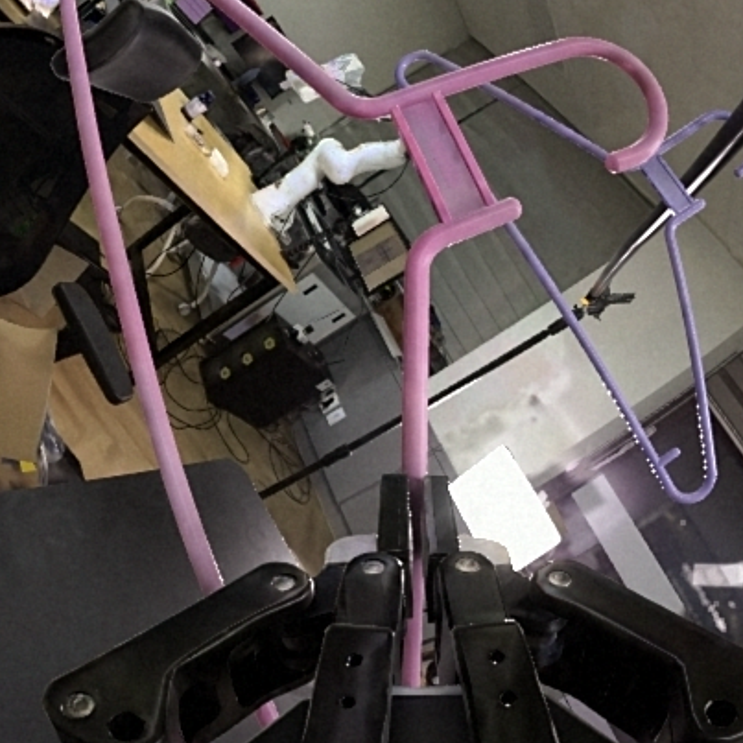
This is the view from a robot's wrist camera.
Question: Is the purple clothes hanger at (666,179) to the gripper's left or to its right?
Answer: Right, that's it.

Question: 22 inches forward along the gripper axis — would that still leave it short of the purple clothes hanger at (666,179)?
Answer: no

